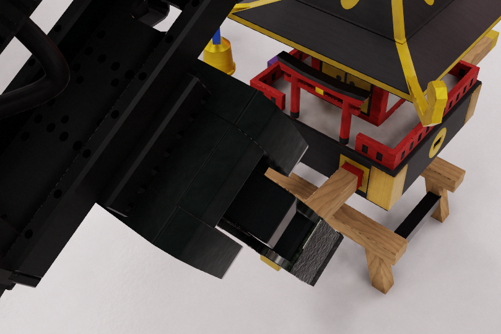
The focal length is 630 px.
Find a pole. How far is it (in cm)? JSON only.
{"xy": [326, 193], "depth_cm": 36.5}
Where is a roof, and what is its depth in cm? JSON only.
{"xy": [382, 6], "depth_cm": 34.0}
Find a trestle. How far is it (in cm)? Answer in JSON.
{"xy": [344, 220], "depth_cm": 43.1}
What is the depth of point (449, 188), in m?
0.466
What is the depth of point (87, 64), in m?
0.186
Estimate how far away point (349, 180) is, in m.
0.373
